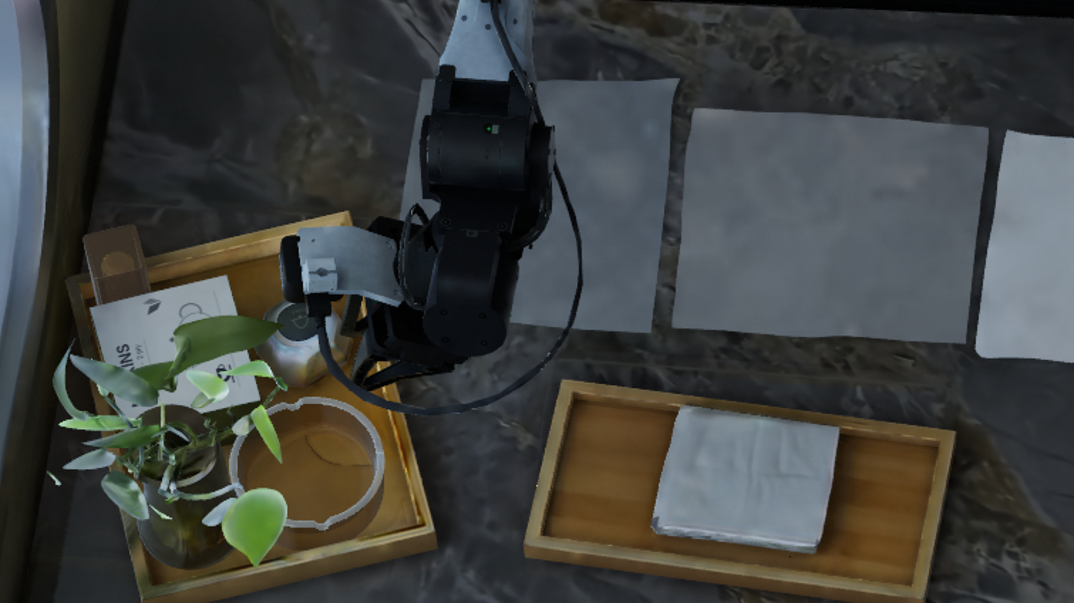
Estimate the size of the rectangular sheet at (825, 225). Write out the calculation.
Actual span: about 21.0 cm
Edge pixels: (681, 215), (975, 237)
Span in pixels = sqrt((975 - 681)^2 + (237 - 215)^2) = 295 px
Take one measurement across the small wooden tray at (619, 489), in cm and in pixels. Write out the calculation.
Actual span: about 28.1 cm
Edge pixels: (540, 466), (941, 521)
Span in pixels = sqrt((941 - 540)^2 + (521 - 466)^2) = 405 px
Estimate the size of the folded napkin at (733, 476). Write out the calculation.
Actual span: about 11.8 cm
Edge pixels: (663, 466), (830, 490)
Span in pixels = sqrt((830 - 663)^2 + (490 - 466)^2) = 169 px
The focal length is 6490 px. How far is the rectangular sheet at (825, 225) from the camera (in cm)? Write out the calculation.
Distance = focal length * actual span / span in pixels = 6490 * 21.0 / 295 = 462.0 cm
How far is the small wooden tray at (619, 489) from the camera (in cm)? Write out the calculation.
Distance = focal length * actual span / span in pixels = 6490 * 28.1 / 405 = 450.3 cm
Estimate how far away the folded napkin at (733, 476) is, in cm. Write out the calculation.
Distance = focal length * actual span / span in pixels = 6490 * 11.8 / 169 = 453.1 cm
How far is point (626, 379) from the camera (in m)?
4.590
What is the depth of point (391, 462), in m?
4.567
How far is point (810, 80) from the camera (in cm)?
471.1
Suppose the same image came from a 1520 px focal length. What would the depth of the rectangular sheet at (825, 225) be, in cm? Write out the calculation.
Distance = focal length * actual span / span in pixels = 1520 * 21.0 / 295 = 108.2 cm
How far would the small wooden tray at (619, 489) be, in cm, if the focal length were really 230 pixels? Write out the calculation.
Distance = focal length * actual span / span in pixels = 230 * 28.1 / 405 = 16.0 cm
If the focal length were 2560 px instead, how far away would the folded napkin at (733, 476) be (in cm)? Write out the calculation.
Distance = focal length * actual span / span in pixels = 2560 * 11.8 / 169 = 178.7 cm
